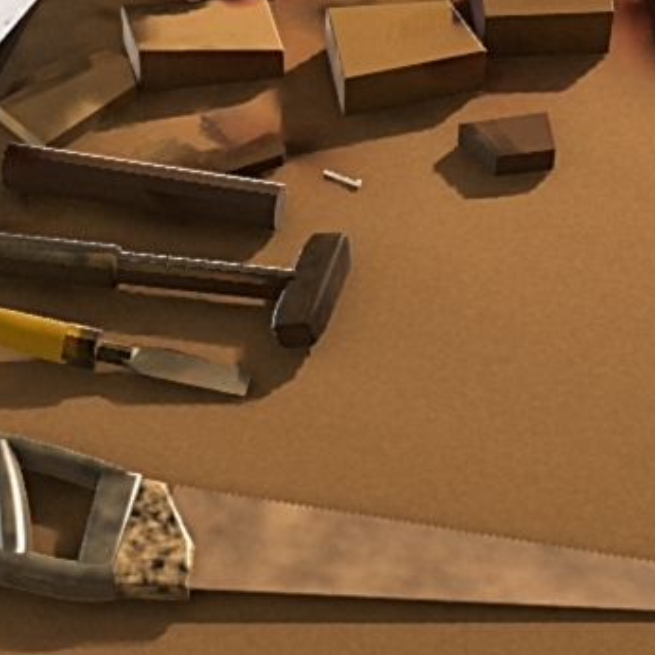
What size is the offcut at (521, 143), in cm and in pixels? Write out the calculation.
Actual size ≈ 6.4 cm
Opposite edges: (467, 151), (553, 140)
Size in pixels = √((553 − 467)² + (151 − 140)²) = 87 px
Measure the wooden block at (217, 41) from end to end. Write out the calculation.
Actual size ≈ 12.2 cm
Opposite edges: (127, 49), (278, 36)
Size in pixels = √((278 − 127)² + (49 − 36)²) = 152 px
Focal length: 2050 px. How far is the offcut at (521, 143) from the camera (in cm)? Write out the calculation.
Distance from the camera = focal length × actual size ÷ size in pixels = 2050 × 6.4 ÷ 87 = 150.8 cm
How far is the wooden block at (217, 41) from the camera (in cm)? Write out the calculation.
Distance from the camera = focal length × actual size ÷ size in pixels = 2050 × 12.2 ÷ 152 = 164.5 cm
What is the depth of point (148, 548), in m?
1.334
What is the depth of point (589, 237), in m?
1.511
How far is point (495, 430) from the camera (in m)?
1.399
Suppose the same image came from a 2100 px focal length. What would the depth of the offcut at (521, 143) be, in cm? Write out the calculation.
Distance from the camera = focal length × actual size ÷ size in pixels = 2100 × 6.4 ÷ 87 = 154.5 cm
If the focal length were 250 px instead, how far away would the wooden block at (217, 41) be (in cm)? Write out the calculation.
Distance from the camera = focal length × actual size ÷ size in pixels = 250 × 12.2 ÷ 152 = 20.1 cm
